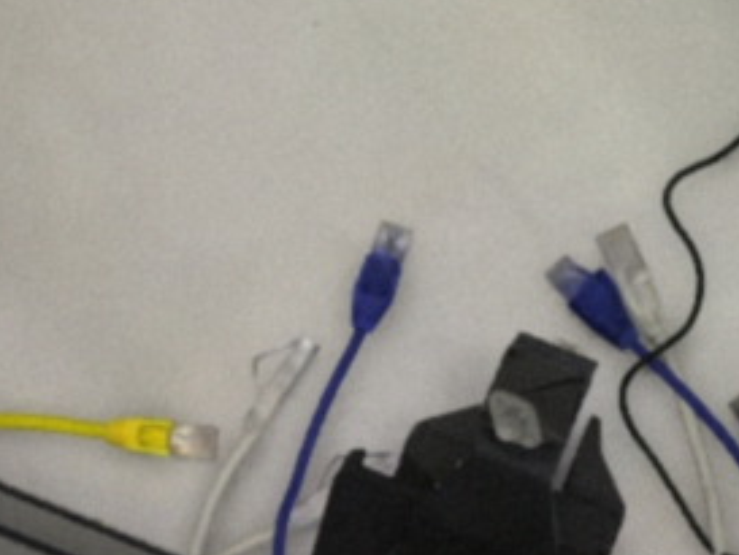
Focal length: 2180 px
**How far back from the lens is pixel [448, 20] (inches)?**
31.2

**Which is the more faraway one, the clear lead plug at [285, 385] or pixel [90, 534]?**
clear lead plug at [285, 385]

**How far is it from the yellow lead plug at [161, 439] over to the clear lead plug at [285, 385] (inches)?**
1.9

